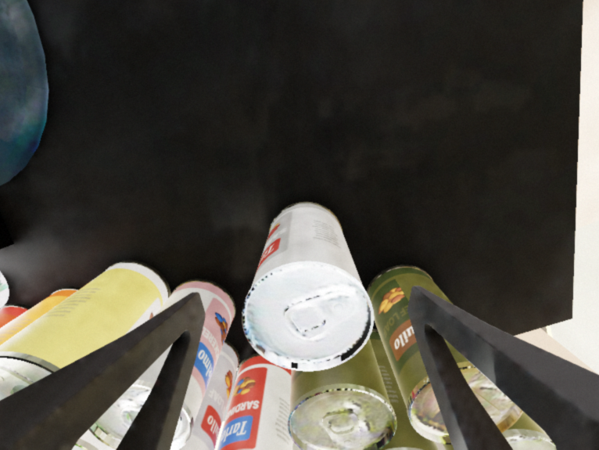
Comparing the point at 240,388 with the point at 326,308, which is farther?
the point at 240,388

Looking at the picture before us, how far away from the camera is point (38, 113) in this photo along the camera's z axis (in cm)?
15.5

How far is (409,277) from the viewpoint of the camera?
176 mm

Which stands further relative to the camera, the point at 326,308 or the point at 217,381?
the point at 217,381

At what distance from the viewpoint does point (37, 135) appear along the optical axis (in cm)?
16.1

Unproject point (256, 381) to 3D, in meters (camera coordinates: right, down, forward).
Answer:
(-0.033, 0.122, 0.198)

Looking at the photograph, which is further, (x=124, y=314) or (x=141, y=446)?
(x=124, y=314)

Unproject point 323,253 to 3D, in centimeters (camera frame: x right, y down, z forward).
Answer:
(1.0, 1.2, 10.5)

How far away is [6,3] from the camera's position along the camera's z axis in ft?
0.435

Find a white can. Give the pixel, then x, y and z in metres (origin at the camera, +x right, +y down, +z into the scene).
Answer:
(334, 319), at (0.014, 0.039, 0.103)

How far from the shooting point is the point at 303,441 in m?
0.132

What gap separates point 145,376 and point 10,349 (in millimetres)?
60

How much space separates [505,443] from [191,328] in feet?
0.351

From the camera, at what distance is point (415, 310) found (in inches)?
4.01

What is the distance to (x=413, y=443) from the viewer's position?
0.443 ft

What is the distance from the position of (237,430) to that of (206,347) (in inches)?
2.55

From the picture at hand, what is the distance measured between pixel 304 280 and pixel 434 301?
46 millimetres

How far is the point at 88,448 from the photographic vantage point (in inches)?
5.28
